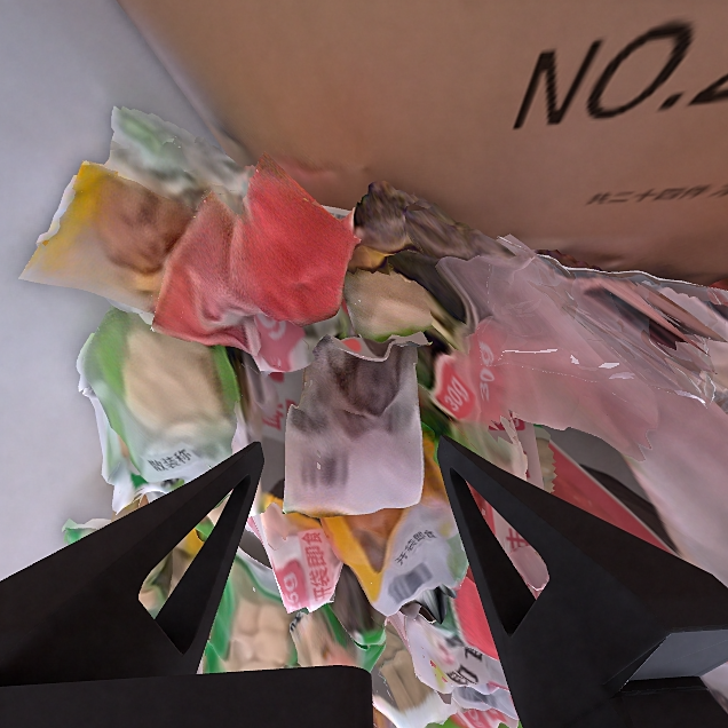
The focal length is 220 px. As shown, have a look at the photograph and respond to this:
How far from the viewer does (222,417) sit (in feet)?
0.440

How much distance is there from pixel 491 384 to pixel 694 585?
10.7 centimetres

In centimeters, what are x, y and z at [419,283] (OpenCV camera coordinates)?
(4.0, -5.7, 15.4)

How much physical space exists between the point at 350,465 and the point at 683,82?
201 millimetres

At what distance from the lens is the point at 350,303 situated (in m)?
0.135

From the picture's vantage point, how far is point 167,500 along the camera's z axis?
0.208 feet

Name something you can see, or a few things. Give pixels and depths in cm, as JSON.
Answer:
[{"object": "red packet", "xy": [273, 256], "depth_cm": 12.4}, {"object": "translucent packet", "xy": [326, 460], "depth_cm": 11.7}]

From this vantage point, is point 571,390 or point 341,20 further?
point 571,390

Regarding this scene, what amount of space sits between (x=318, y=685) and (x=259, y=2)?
214 mm

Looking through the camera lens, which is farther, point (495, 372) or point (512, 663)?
point (495, 372)

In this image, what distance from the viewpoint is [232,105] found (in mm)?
152

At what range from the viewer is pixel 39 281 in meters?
0.121

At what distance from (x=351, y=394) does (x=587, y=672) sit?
0.100m

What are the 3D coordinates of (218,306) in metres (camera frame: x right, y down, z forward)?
(-0.077, -0.031, 0.118)

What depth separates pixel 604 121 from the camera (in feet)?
0.301

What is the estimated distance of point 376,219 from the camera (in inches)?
5.31

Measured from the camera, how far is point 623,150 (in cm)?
9.9

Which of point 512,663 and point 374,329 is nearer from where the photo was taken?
point 512,663
